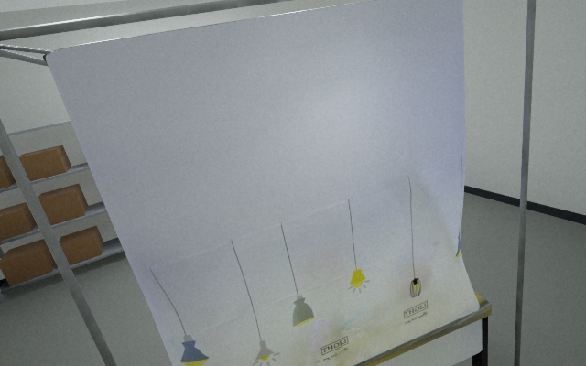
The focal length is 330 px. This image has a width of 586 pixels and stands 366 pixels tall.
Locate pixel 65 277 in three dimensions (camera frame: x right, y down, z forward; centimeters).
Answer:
(-43.9, 18.3, 63.8)

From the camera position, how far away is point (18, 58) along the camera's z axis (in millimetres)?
703

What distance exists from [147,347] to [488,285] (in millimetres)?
2498

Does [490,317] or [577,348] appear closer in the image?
[577,348]

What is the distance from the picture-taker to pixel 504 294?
2.250 metres

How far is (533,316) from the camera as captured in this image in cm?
203.8

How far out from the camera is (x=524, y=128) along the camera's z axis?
0.965 m

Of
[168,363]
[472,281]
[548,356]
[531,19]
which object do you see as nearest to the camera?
[531,19]

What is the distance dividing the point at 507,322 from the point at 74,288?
2.318 m

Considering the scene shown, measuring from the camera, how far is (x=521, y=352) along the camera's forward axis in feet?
5.990

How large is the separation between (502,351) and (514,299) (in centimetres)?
47.7

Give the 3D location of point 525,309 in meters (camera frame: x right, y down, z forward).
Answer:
(1.470, 0.803, 2.095)

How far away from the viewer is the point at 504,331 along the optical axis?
1.973 m

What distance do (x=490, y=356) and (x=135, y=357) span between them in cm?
228.8

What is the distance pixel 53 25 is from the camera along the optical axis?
0.539m

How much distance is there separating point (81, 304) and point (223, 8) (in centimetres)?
64.2

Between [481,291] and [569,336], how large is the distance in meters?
0.520

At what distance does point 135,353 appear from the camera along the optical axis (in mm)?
2374

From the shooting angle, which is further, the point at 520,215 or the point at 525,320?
the point at 525,320

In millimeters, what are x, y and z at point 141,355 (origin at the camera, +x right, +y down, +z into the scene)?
(-1075, 1225, 2346)

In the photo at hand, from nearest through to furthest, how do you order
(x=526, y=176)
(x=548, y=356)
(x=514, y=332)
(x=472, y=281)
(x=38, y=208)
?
1. (x=38, y=208)
2. (x=526, y=176)
3. (x=548, y=356)
4. (x=514, y=332)
5. (x=472, y=281)

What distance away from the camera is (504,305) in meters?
2.161

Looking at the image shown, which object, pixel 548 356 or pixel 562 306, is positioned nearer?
pixel 548 356
